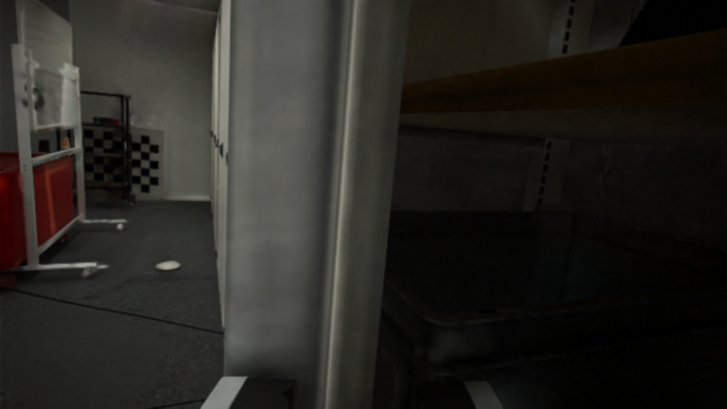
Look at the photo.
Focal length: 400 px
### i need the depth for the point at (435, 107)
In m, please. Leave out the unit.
0.287

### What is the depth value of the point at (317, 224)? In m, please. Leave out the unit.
0.080

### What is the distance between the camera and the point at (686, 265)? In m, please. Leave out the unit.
0.662

